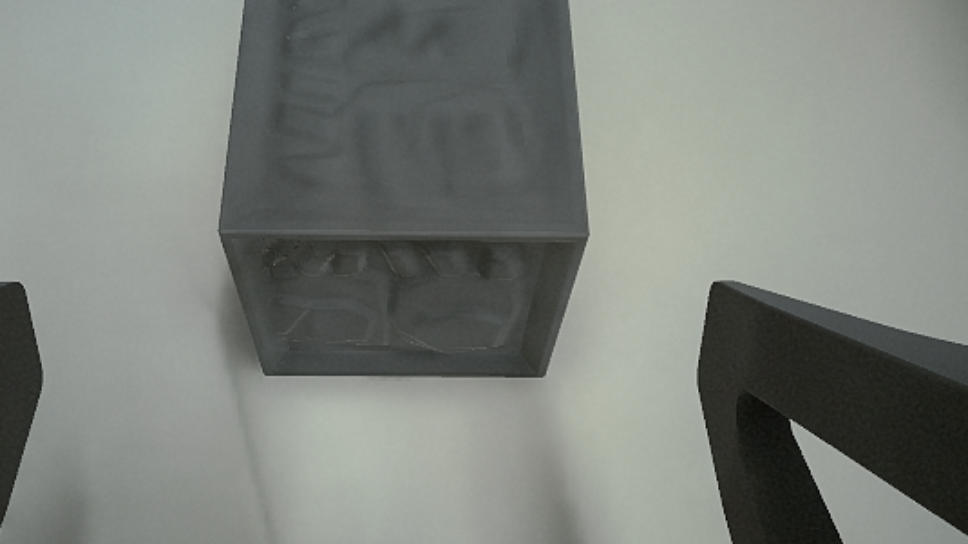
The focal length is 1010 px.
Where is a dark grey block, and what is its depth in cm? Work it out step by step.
Pixel: (465, 94)
Endpoints: (224, 167), (584, 171)
Size in pixels = sqrt((584 - 224)^2 + (171 - 167)^2) = 360 px
True size ≈ 5.3 cm
Distance from the camera = focal length * true size / size in pixels = 1010 * 5.3 / 360 = 14.9 cm
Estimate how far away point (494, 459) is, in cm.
18.5
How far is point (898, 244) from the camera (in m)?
0.208
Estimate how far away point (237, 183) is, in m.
0.149
